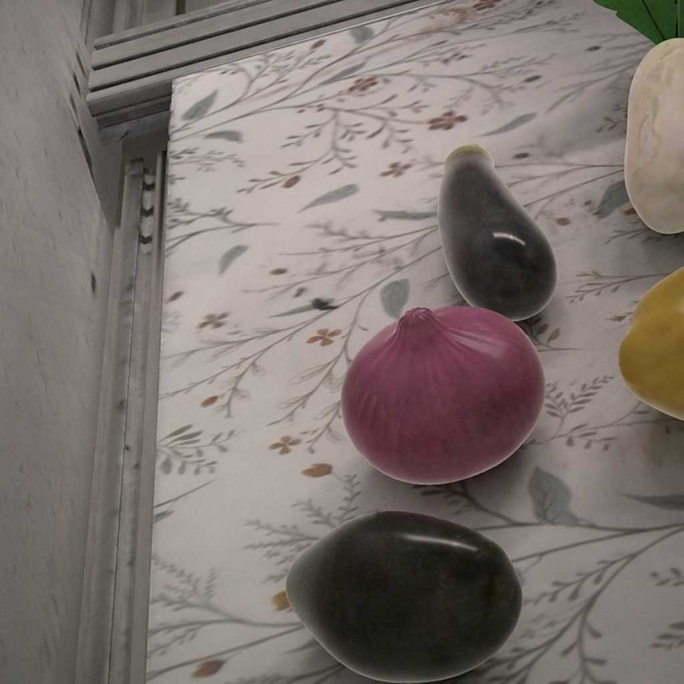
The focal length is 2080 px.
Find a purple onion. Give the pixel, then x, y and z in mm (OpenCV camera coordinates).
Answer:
[479, 380], at (49, 14, 743)

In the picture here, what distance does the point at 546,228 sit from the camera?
0.914m

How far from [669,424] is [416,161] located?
0.274 m

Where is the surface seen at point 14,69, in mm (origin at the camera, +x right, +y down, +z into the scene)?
(-168, -140, 1065)

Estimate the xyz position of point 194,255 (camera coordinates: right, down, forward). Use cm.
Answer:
(-7.0, -4.1, 98.2)

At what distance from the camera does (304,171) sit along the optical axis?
1.024m

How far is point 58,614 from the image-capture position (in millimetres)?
870

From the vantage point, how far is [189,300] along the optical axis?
0.947m

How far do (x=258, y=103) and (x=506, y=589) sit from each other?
1.646 ft

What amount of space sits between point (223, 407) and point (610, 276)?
17.1 cm

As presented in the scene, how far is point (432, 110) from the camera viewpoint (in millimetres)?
1041

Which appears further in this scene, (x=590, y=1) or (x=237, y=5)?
(x=237, y=5)

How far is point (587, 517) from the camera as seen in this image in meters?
0.736

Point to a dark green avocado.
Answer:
(385, 596)

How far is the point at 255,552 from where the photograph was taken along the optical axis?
77.3cm

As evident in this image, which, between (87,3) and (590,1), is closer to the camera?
(590,1)

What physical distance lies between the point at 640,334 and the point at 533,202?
206mm

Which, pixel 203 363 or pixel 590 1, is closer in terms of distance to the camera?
pixel 203 363

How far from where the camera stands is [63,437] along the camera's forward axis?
0.959 m
